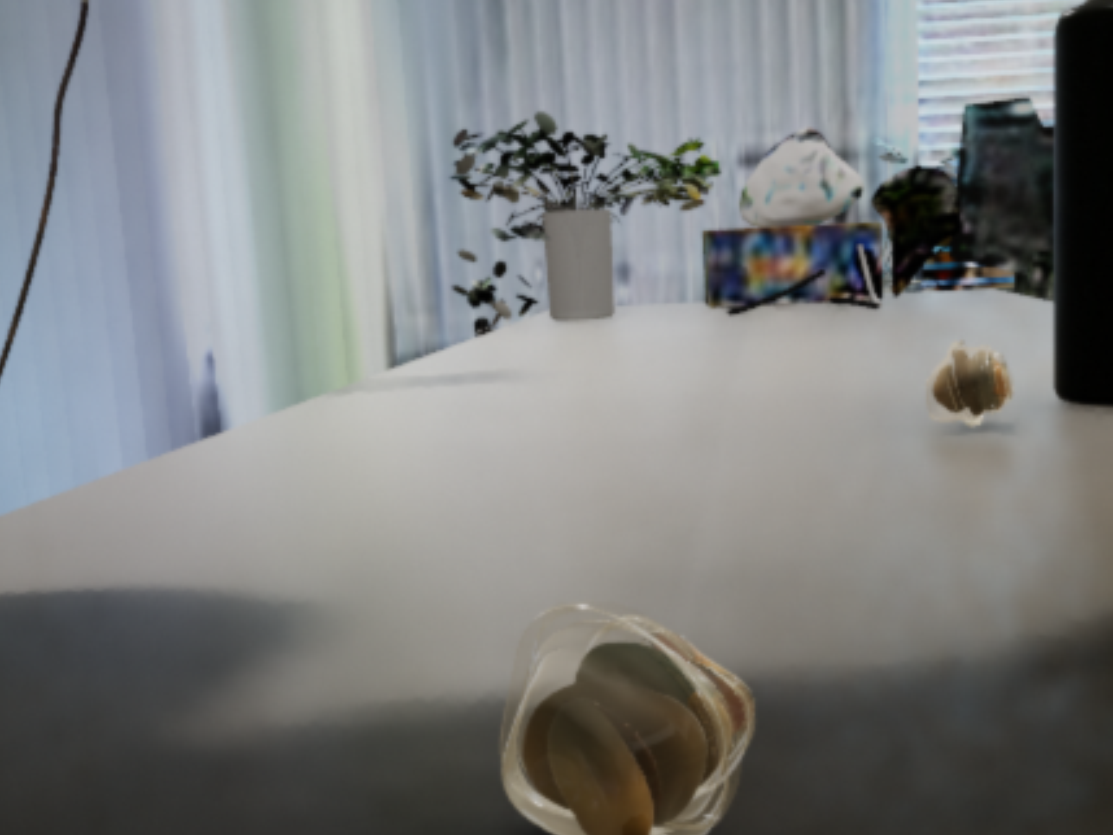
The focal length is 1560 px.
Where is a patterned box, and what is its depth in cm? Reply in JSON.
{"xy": [766, 273], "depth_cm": 204.0}
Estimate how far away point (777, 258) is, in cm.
203.7
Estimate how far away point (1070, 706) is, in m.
0.299
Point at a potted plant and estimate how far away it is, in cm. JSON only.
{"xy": [694, 185], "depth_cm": 189.3}
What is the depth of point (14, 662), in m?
0.374
